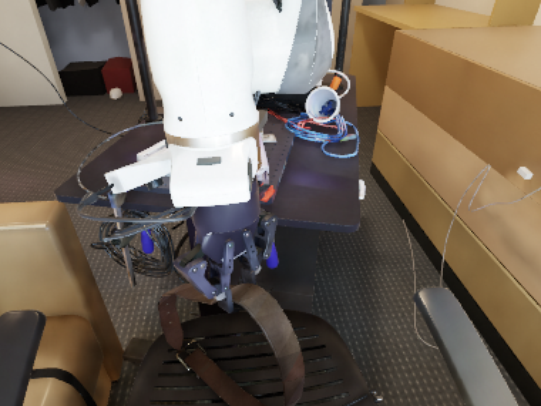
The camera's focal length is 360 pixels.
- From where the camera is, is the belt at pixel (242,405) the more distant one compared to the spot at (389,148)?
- No
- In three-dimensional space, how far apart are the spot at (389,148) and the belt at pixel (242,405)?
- 1.60 meters
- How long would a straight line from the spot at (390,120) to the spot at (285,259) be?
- 1.03 meters
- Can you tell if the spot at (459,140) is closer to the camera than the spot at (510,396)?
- No
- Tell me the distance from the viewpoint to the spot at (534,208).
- 1.01 meters
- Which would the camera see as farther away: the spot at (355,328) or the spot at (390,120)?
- The spot at (390,120)
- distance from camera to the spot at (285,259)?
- 1.29 meters
